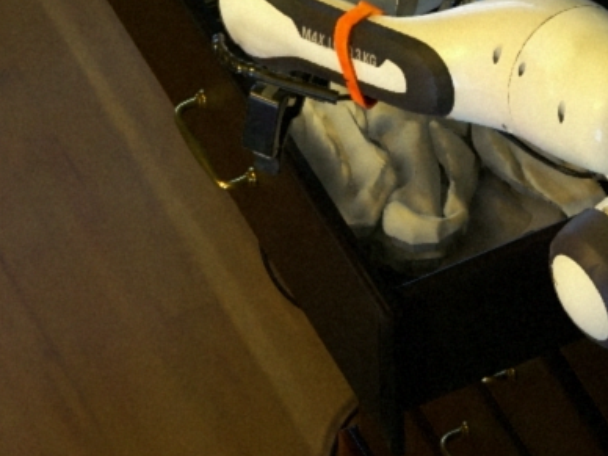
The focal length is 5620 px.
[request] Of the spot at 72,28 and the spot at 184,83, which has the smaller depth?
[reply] spot at 184,83
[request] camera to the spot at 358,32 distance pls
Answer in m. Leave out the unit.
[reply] 4.1
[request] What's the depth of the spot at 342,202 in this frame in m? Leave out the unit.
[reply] 4.6
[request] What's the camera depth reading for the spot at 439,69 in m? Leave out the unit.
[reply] 4.0
